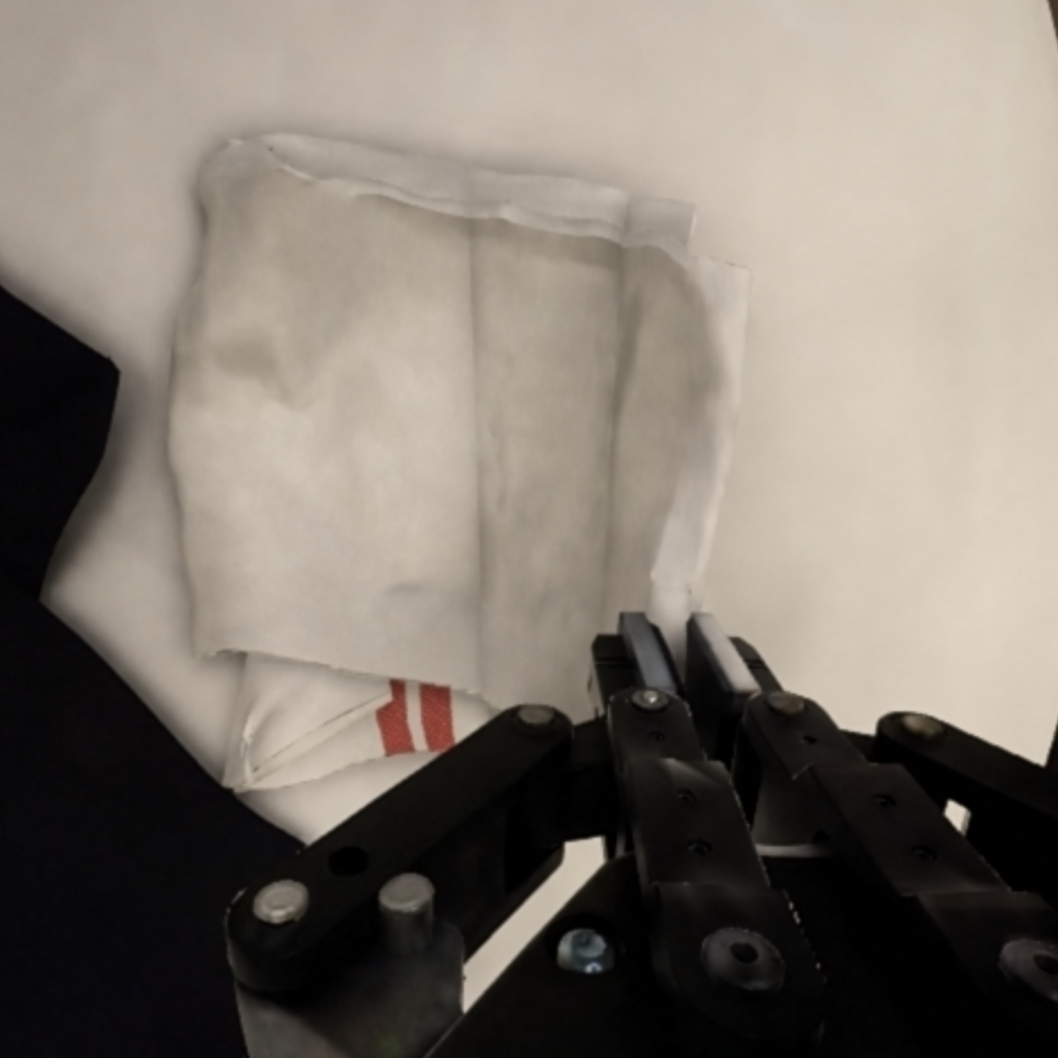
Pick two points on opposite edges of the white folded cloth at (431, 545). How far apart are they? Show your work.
Real size ~ 17.6 cm
Opposite edges: (402, 753), (484, 169)
Size in pixels = sqrt((484 - 402)**2 + (753 - 169)**2) = 590 px
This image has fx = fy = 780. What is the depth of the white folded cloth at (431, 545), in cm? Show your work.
Distance = focal length * real size / size in pixels = 780 * 17.6 / 590 = 23.3 cm
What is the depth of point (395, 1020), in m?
0.077
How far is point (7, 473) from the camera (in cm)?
21.7
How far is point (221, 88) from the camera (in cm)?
19.3
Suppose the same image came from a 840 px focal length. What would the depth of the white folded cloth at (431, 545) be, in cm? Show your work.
Distance = focal length * real size / size in pixels = 840 * 17.6 / 590 = 25.1 cm
